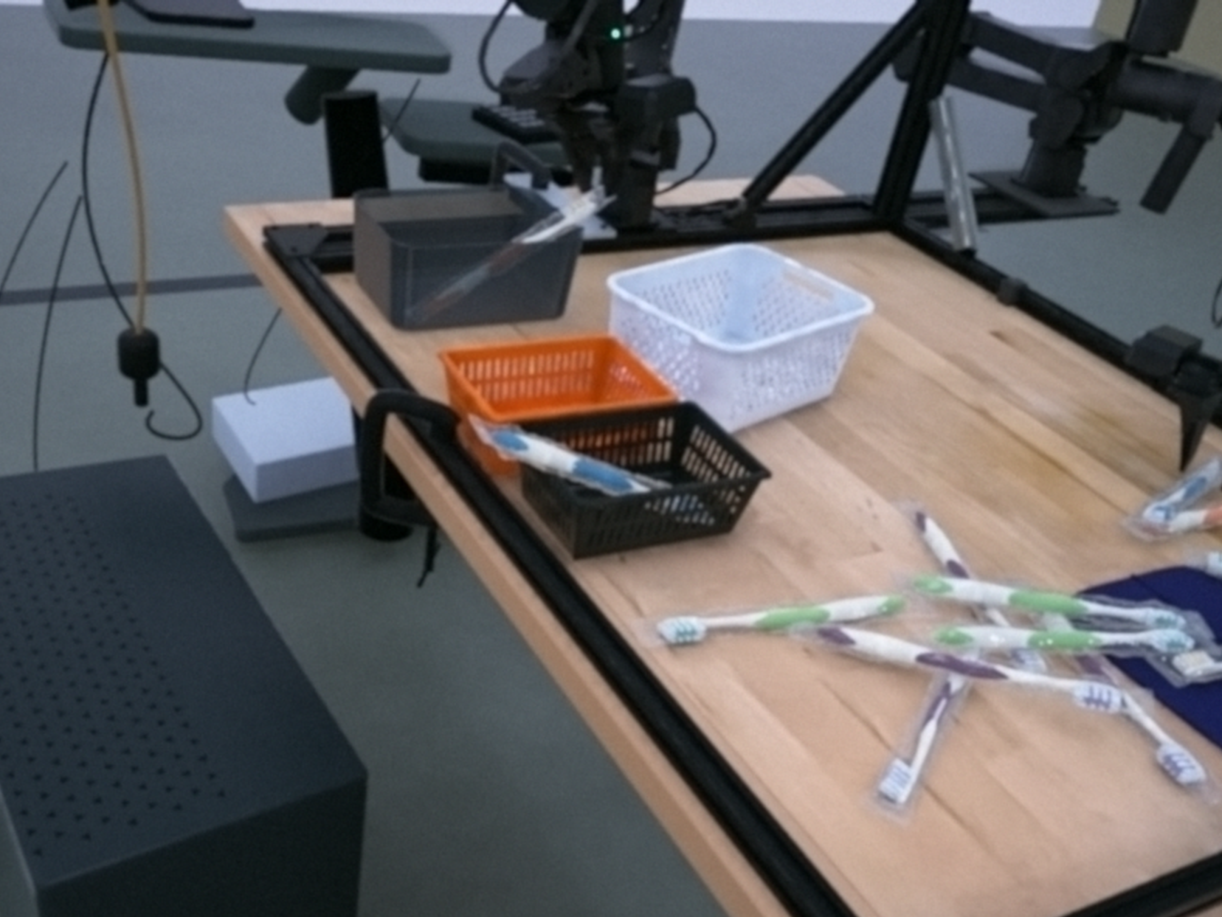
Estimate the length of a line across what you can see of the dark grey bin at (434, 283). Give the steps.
Real span ≈ 20.2 cm
Opposite edges: (355, 262), (578, 254)
Span in pixels = √((578 - 355)² + (262 - 254)²) = 223 px
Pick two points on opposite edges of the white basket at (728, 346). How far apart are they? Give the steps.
Real span ≈ 21.6 cm
Opposite edges: (615, 273), (835, 383)
Span in pixels = √((835 - 615)² + (383 - 273)²) = 246 px
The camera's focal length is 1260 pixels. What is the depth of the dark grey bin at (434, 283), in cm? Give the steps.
Distance from the camera = focal length × real span / span in pixels = 1260 × 20.2 / 223 = 114.1 cm
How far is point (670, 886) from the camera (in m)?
1.626
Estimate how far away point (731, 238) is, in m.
1.388
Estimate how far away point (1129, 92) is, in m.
1.470
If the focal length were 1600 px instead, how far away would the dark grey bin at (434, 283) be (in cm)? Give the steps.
Distance from the camera = focal length × real span / span in pixels = 1600 × 20.2 / 223 = 144.9 cm
